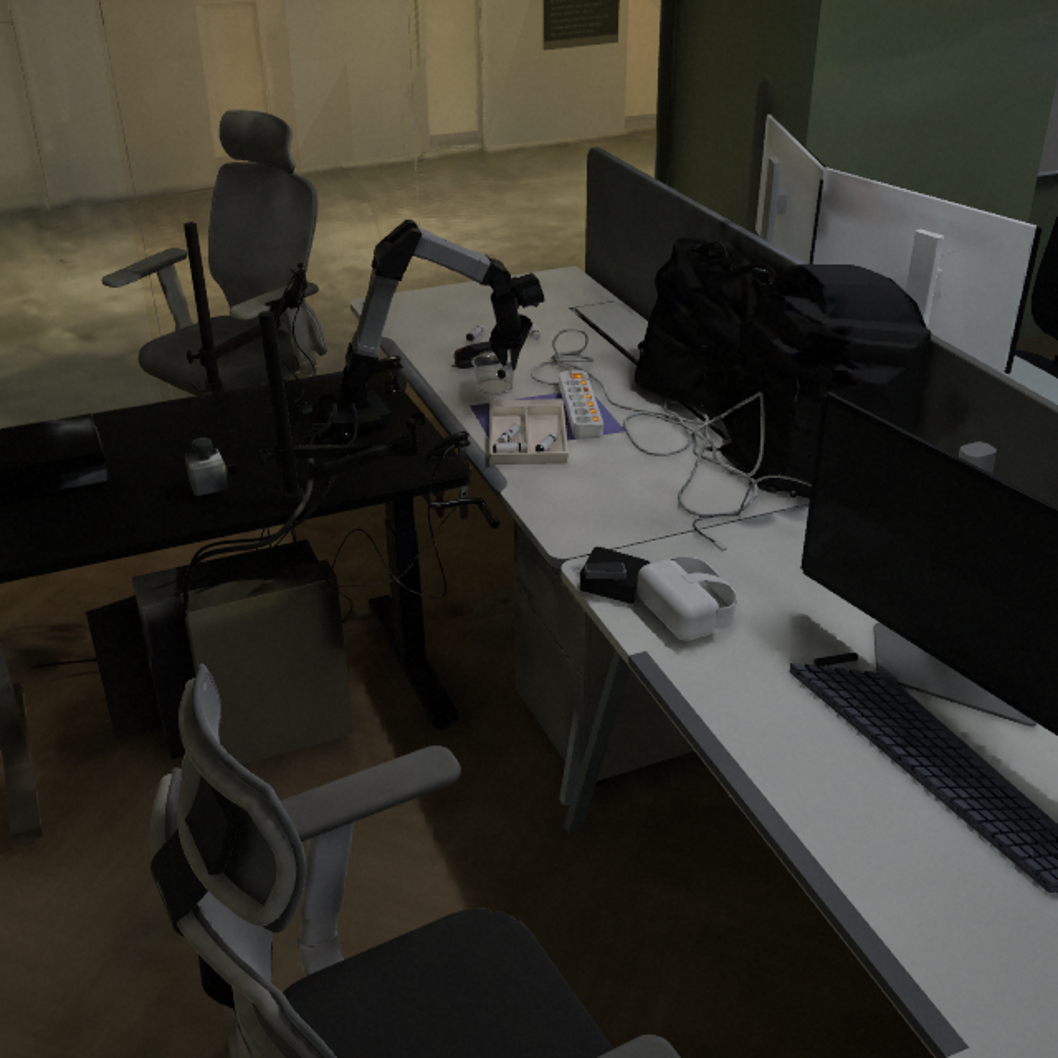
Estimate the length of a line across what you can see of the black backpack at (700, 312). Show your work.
True size: about 41.6 cm
Edges: (666, 398), (729, 243)
Size in pixels = sqrt((729 - 666)^2 + (398 - 243)^2) = 167 px
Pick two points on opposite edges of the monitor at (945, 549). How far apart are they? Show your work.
True size: about 45.5 cm
Edges: (902, 685), (980, 441)
Size in pixels = sqrt((980 - 902)^2 + (685 - 441)^2) = 256 px
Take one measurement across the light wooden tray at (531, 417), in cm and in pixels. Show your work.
True size: about 18.5 cm
Edges: (489, 431), (564, 431)
Size in pixels = 564 - 489 = 75 px
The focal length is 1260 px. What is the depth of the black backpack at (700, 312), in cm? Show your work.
Distance = focal length * true size / size in pixels = 1260 * 41.6 / 167 = 313.9 cm
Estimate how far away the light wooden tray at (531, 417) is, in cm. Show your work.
Distance = focal length * true size / size in pixels = 1260 * 18.5 / 75 = 310.8 cm
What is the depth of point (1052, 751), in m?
2.085
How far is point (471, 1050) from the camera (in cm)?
192.2
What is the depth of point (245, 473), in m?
2.819
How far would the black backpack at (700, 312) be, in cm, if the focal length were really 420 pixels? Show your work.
Distance = focal length * true size / size in pixels = 420 * 41.6 / 167 = 104.6 cm
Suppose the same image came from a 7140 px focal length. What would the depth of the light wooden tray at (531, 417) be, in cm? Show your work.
Distance = focal length * true size / size in pixels = 7140 * 18.5 / 75 = 1761.2 cm
